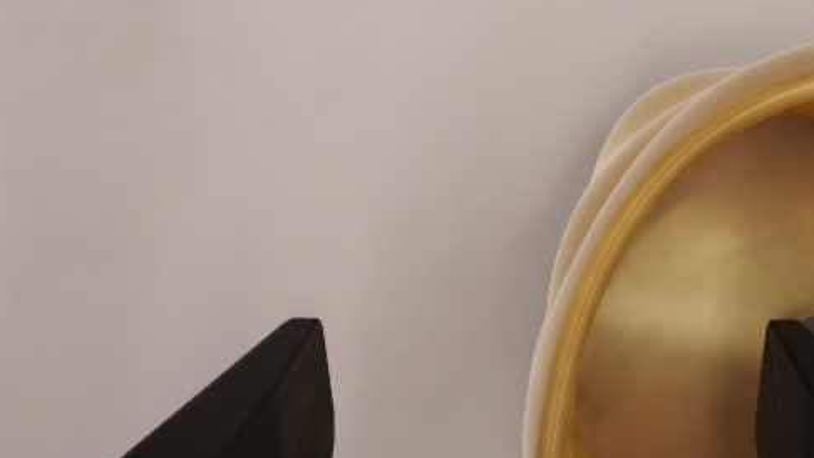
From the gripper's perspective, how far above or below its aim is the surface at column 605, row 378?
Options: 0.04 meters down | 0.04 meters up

0.04 meters down

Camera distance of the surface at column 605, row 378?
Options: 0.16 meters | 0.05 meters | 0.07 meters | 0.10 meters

0.16 meters

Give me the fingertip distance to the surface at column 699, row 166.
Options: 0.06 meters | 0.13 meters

0.06 meters

